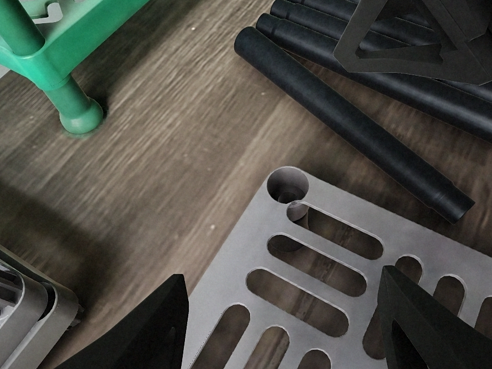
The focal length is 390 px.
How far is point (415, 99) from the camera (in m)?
0.28
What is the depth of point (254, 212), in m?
0.19
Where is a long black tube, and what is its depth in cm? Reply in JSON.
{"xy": [443, 189], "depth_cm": 23.8}
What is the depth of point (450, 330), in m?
0.07
